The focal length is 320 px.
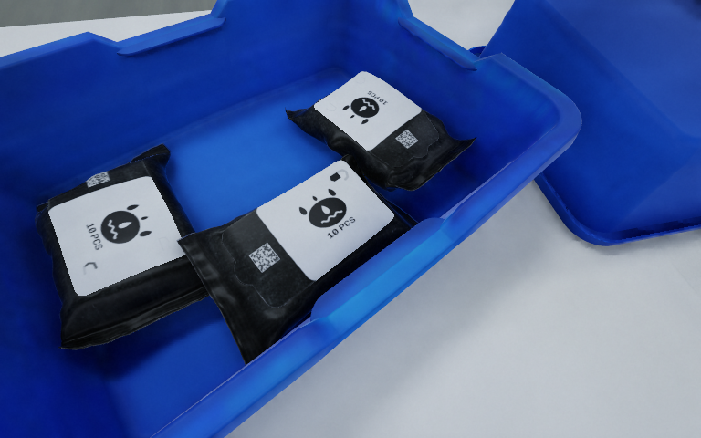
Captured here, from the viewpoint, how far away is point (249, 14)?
0.247m

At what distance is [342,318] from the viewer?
0.129 meters

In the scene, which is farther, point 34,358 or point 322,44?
point 322,44

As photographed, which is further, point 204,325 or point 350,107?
point 350,107

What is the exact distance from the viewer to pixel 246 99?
284 millimetres

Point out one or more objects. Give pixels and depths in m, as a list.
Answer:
- black package (372, 133): 0.230 m

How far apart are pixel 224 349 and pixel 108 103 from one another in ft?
0.600

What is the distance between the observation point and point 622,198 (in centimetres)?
21.4

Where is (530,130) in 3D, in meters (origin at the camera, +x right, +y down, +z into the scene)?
(0.115, -0.056, 0.206)

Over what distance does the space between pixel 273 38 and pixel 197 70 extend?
6.8 centimetres

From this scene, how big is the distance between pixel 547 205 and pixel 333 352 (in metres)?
0.196

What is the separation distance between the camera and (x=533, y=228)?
0.785 ft

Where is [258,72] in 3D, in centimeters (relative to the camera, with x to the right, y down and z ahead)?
(-7.9, -12.6, 27.7)

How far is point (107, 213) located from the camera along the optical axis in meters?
0.185

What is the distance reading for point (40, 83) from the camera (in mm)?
193

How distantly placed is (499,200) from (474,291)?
0.083 m

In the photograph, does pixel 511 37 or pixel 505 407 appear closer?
pixel 505 407

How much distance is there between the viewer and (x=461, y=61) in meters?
0.223
